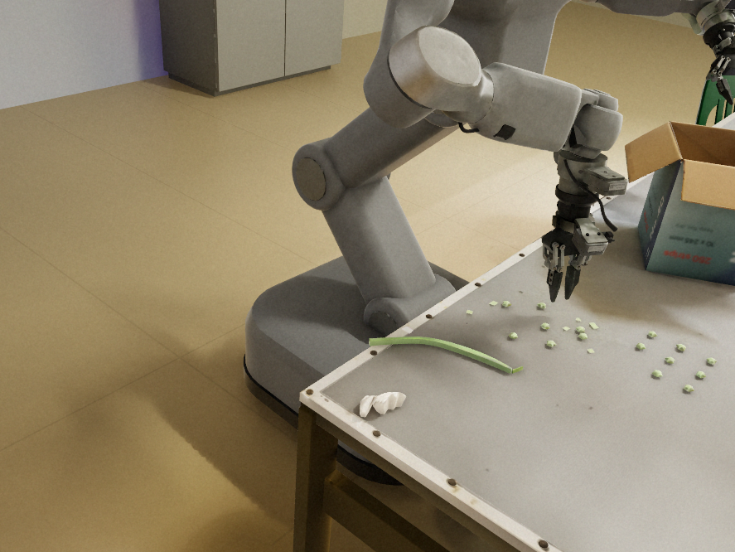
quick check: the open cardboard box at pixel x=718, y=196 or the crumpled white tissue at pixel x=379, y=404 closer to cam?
the crumpled white tissue
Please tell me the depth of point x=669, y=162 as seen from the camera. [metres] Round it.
1.3 meters
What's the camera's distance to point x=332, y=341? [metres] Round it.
1.6 meters
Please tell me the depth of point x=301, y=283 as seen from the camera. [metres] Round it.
1.8 meters
